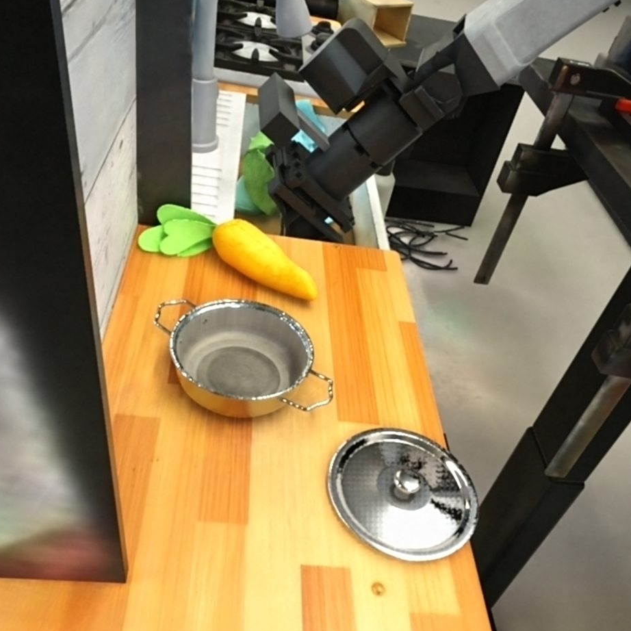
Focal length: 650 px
- How far is the yellow toy vegetable at (246, 239) from where the picture was taken (centimeters)?
- 54 cm
- Could you tell me how far apart the yellow toy vegetable at (246, 239) and the surface at (328, 323) really are (centimeters)?
- 10 cm
- Camera distance of the silver pot lid at (392, 508) (centimeters)?
- 40 cm
- Which is nearer to us in this shot, the surface at (475, 332) or the surface at (23, 525)?
- The surface at (23, 525)
- At what distance from the camera does the surface at (48, 363) appear (centimeters)?
- 23 cm
- How far away does the surface at (478, 46) sit from the point where this was shot (centimeters)?
- 53 cm
- In three-dimensional space, how far apart are the silver pot lid at (392, 508) and the surface at (475, 332) (centimeters)?
- 114 cm
- Could you estimate how far the surface at (328, 323) is from the camera (centimeters)?
- 53 cm
